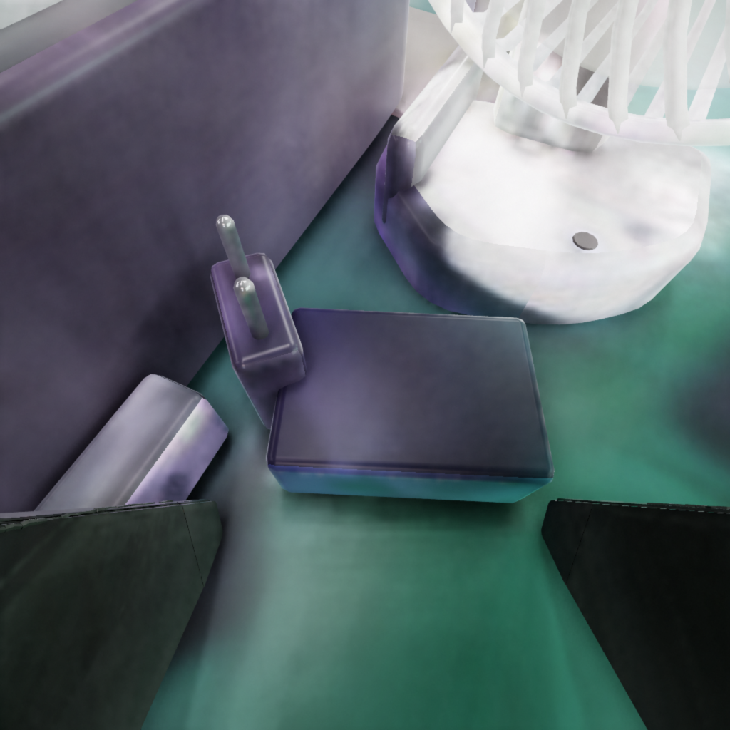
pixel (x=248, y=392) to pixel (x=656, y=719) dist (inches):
4
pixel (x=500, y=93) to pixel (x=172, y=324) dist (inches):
6
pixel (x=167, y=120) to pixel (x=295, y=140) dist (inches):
2
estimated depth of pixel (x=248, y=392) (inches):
4
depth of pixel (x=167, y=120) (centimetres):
8
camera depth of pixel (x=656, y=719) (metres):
0.06
